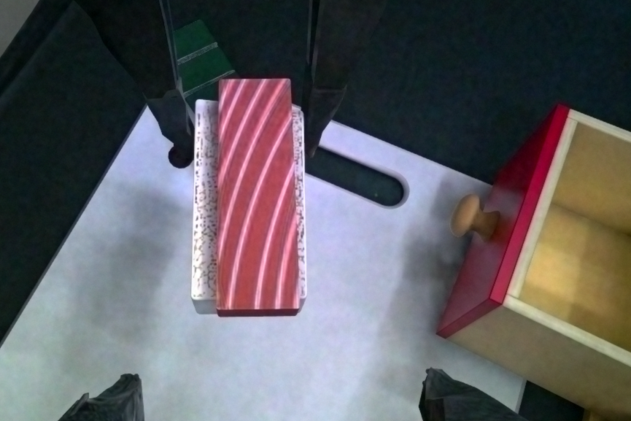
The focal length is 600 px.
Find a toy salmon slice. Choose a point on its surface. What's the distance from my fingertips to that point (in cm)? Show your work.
Where the fingertips would meet: pixel (279, 382), depth: about 14.4 cm
Toy salmon slice: pixel (258, 186), depth: about 18.3 cm
Ahead = object depth - fingertip depth = 18.3 - 14.4 = 3.9 cm
Right of the fingertips: about -0.5 cm
Down from the fingertips: about -4.6 cm
Distance = sqrt(ahead^2 + right^2 + down^2) = sqrt(3.9^2 + (-0.5)^2 + (-4.6)^2) = 6.1 cm
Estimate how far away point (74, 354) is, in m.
0.340
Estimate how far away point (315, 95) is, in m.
0.200
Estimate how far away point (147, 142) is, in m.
0.395
